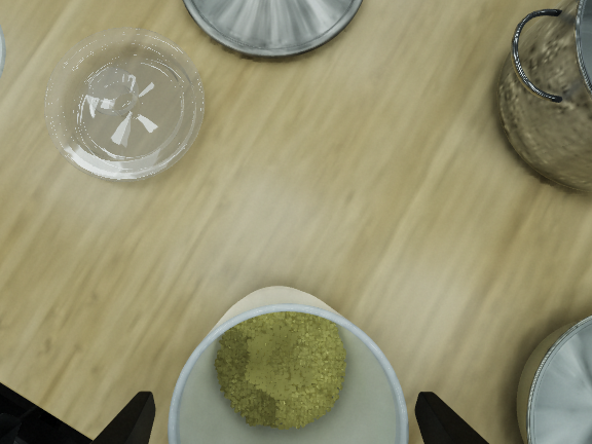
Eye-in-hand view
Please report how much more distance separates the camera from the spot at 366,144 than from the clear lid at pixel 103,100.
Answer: Relative to the camera, the spot at 366,144 is deeper than the clear lid at pixel 103,100 by 4.2cm.
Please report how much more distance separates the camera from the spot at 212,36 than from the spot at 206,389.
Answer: Relative to the camera, the spot at 212,36 is deeper than the spot at 206,389 by 5.6cm.
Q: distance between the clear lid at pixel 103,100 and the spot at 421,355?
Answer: The direct distance between the clear lid at pixel 103,100 and the spot at 421,355 works out to 22.4cm.
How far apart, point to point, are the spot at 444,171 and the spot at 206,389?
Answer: The distance separating the spot at 444,171 and the spot at 206,389 is roughly 17.6cm.
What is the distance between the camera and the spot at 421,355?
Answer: In this image, the depth of the spot at 421,355 is roughly 18.2cm.
